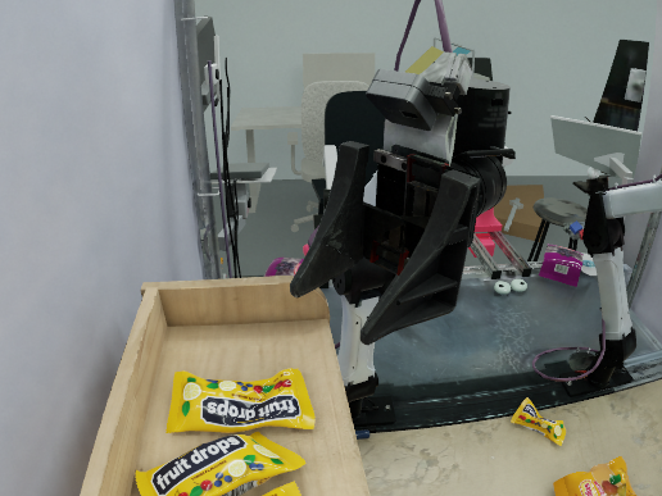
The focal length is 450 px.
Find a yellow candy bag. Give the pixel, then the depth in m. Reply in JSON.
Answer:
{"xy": [524, 412], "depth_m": 0.837}

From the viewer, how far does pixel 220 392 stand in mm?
358

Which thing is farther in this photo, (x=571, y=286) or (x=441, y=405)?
(x=571, y=286)

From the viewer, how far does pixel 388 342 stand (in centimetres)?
108.1

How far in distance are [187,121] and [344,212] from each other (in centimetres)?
58.1

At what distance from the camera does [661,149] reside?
111.9 cm

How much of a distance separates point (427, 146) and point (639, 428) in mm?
917

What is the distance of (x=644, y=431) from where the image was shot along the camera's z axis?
2.526ft

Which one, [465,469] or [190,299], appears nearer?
[190,299]

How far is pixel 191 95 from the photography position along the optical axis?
0.78 m

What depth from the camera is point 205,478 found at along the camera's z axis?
0.910 feet

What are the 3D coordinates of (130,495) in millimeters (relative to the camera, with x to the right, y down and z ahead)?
(-146, 193, 280)

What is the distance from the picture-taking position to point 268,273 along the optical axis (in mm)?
1222

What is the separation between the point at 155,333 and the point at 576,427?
2.836ft

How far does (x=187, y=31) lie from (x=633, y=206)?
915mm

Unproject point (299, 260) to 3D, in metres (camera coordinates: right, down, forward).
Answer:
(-0.090, 0.037, 1.280)

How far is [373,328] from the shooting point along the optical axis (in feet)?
0.93

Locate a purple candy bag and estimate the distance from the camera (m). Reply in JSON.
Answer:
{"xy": [568, 271], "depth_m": 1.265}

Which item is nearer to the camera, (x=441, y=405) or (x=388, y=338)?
(x=441, y=405)
